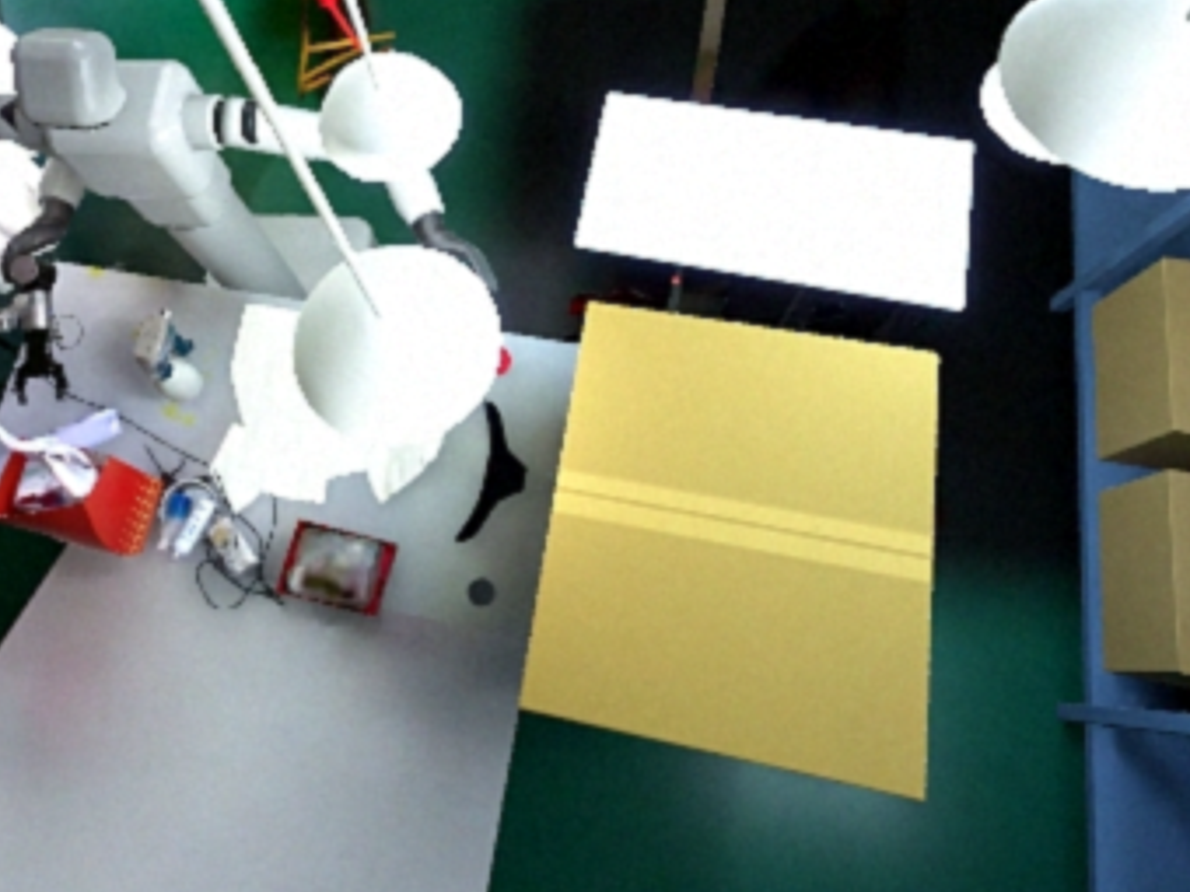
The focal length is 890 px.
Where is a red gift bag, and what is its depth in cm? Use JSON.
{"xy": [124, 505], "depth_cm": 177.9}
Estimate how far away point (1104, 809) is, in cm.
199.2
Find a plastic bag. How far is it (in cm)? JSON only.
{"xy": [351, 575], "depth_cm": 175.4}
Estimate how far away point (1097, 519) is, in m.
2.206
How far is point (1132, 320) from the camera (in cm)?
219.3
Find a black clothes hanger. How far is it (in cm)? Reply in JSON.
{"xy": [505, 463], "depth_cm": 185.6}
